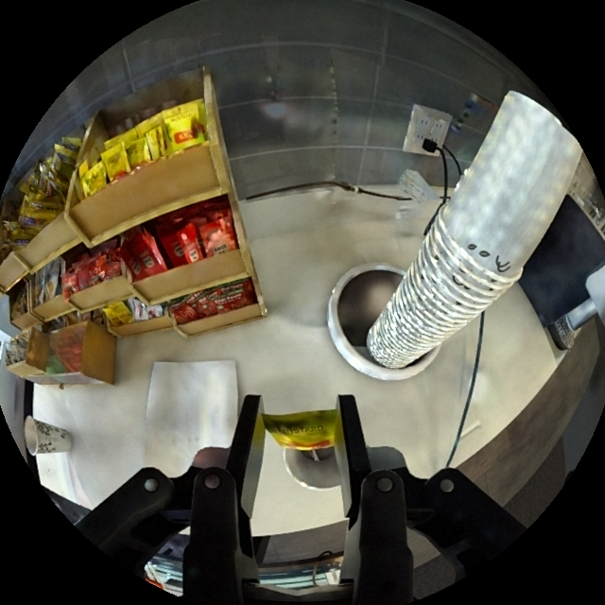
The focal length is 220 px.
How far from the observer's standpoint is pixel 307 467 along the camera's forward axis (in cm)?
23.3

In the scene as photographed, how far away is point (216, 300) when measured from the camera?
334 millimetres

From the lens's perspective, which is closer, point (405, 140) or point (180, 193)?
point (180, 193)

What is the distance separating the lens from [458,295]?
5.76 inches

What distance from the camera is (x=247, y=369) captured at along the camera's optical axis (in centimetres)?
35.2

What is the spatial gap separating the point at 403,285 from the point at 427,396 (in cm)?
24.0

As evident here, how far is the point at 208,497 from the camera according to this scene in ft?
0.123

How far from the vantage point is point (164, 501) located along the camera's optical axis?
0.033 m

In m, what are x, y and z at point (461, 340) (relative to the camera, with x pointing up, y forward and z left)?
(-0.080, 0.371, -0.333)

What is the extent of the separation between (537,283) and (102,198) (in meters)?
0.901

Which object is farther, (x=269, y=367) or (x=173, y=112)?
(x=269, y=367)

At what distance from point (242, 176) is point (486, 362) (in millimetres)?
630

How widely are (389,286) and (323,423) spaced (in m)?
0.368

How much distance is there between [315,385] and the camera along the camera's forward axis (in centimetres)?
34.0

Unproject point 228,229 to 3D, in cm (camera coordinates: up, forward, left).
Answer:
(9.2, 25.5, 9.3)

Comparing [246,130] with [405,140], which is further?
[405,140]

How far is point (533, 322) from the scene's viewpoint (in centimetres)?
38.4
